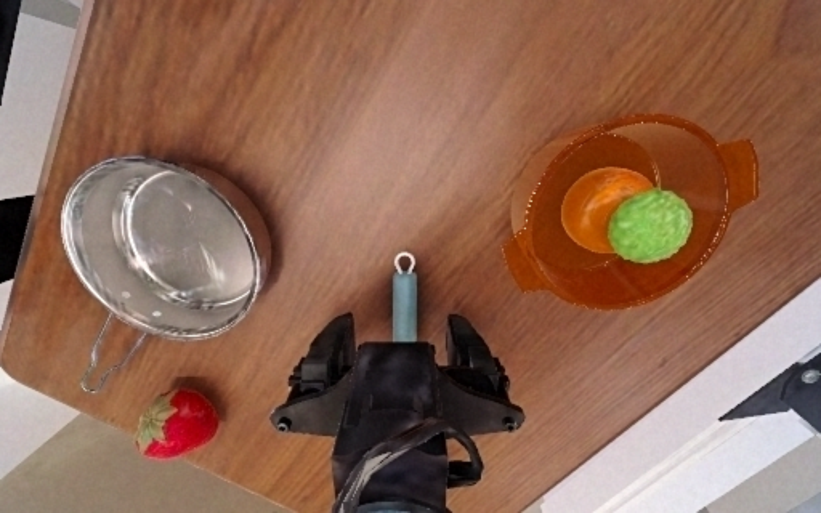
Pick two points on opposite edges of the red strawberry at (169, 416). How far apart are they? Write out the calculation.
Physical size ≈ 4.2 cm
Edge pixels: (158, 394), (187, 453)
Size in the image = sqrt((187 - 158)^2 + (453 - 394)^2) = 66 px
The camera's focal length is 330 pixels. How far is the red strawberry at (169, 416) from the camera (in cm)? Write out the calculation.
Depth = focal length * physical size / size in the image = 330 * 4.2 / 66 = 21.0 cm
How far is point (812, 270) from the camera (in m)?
0.181
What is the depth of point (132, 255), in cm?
19.0
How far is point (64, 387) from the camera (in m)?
0.230
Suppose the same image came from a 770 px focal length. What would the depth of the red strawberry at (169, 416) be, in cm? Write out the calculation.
Depth = focal length * physical size / size in the image = 770 * 4.2 / 66 = 49.0 cm
